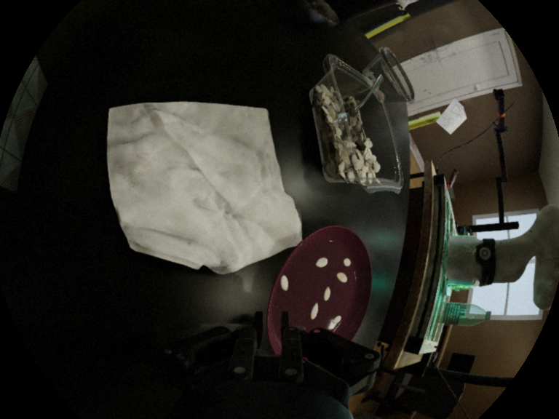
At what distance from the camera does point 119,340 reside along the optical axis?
103 millimetres

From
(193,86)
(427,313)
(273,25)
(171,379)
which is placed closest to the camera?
(171,379)

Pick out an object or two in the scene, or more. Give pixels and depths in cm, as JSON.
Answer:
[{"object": "water bottle", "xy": [459, 311], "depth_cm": 32.5}, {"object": "white paper towel", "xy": [188, 201], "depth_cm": 14.6}, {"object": "spoon", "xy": [381, 79], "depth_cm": 25.0}, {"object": "clear plastic box", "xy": [359, 87], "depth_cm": 25.4}]

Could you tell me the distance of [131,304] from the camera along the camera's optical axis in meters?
0.117

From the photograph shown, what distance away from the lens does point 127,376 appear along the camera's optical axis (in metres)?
0.096

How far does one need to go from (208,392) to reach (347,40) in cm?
66.8

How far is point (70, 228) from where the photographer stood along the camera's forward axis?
0.094 metres

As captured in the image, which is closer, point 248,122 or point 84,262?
point 84,262

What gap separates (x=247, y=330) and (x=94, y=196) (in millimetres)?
158

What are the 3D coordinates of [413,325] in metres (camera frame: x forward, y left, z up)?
(0.323, -0.303, -0.262)

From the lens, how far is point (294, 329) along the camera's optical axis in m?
0.129

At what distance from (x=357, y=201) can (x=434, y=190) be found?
388 mm

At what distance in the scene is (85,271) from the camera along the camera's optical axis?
3.84 inches

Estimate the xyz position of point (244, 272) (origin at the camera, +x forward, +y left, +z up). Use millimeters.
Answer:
(179, 33, -59)

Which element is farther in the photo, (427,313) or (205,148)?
(427,313)

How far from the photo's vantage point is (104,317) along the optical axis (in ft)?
0.328

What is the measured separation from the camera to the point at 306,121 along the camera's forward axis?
0.807 ft

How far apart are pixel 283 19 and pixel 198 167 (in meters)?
0.343
